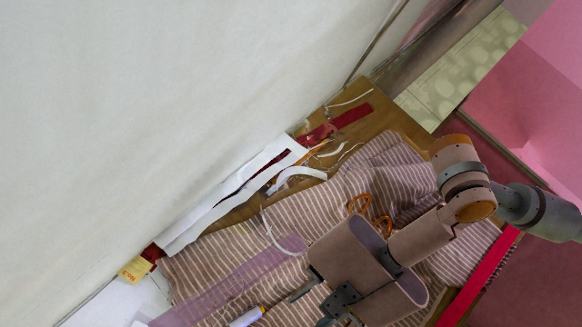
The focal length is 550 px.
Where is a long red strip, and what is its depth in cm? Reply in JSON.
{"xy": [482, 273], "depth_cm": 96.3}
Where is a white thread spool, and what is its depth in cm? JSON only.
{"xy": [246, 318], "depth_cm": 79.4}
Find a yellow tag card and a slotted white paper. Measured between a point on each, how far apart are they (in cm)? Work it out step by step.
Yellow tag card: pixel (136, 271), depth ≈ 79.6 cm
Slotted white paper: pixel (187, 220), depth ≈ 82.8 cm
Difference in the image plane ≈ 9.8 cm
Depth difference = 82.8 − 79.6 = 3.2 cm
Distance = √(difference in the image plane² + depth difference²) = √(9.8² + 3.2²) = 10.3 cm
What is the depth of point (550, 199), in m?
0.689
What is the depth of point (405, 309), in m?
0.680
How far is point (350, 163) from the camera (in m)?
0.992
